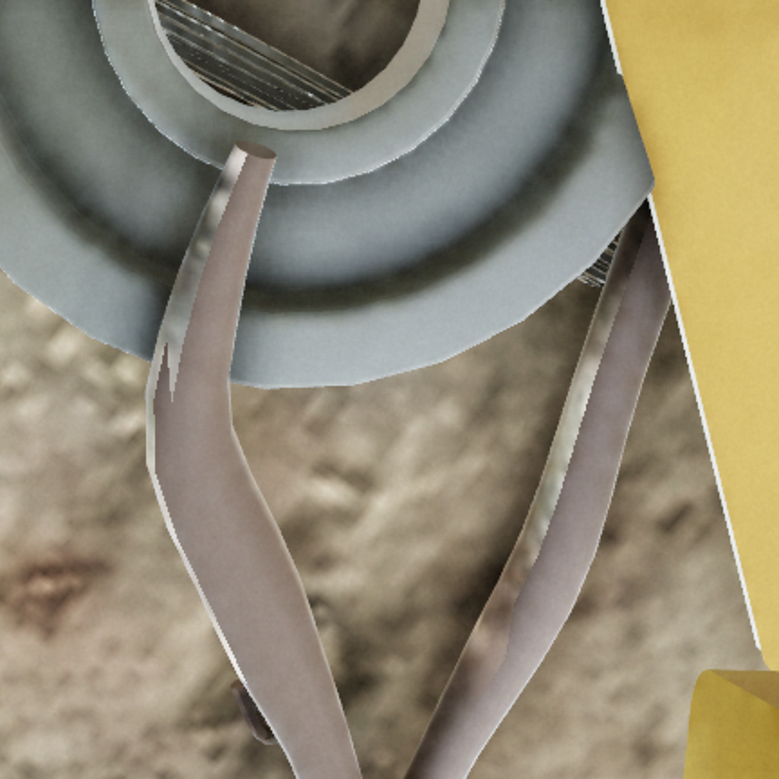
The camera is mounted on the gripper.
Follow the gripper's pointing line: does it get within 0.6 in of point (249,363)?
no

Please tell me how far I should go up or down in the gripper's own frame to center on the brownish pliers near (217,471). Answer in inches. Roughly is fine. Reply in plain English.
Move the gripper 2 in down.

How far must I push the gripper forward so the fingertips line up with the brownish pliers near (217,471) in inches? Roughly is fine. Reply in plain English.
5 in or so.

